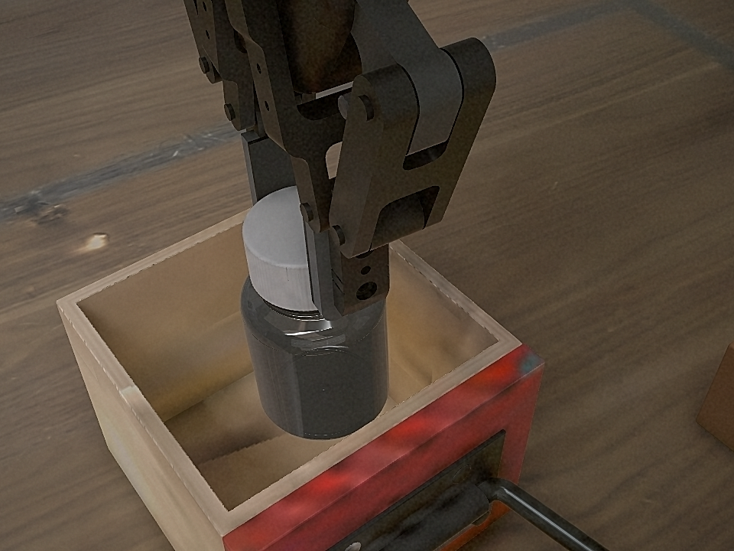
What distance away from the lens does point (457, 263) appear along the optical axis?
0.439 metres

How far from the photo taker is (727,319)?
41.3 cm

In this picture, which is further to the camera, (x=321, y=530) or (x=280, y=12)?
(x=321, y=530)

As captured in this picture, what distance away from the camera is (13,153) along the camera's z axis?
503 millimetres

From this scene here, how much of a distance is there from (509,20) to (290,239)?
408mm

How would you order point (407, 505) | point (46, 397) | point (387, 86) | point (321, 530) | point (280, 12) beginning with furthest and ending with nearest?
point (46, 397) > point (407, 505) > point (321, 530) > point (280, 12) > point (387, 86)

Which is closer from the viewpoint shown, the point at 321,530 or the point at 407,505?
the point at 321,530

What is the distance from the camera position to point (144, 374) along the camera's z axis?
340 millimetres

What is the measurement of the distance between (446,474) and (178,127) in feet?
1.040

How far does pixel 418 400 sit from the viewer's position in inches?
10.55

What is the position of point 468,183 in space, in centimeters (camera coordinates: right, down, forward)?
(5.5, -5.0, 48.3)

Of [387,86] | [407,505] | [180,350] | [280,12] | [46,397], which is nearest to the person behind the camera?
[387,86]

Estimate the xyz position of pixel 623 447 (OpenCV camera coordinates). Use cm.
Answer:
(10.4, 7.0, 36.3)

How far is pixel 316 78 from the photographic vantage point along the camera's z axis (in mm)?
194

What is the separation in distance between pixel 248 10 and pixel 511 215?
0.979 ft

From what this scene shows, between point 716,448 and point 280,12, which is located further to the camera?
point 716,448

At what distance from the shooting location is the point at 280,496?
24.4 cm

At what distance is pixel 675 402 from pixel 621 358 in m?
0.030

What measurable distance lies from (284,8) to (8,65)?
45.1 centimetres

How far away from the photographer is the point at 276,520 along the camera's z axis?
0.239 metres

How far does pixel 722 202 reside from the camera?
0.471 metres

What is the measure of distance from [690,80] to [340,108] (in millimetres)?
438

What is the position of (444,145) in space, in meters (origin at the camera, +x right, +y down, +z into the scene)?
(0.016, -0.026, 0.179)
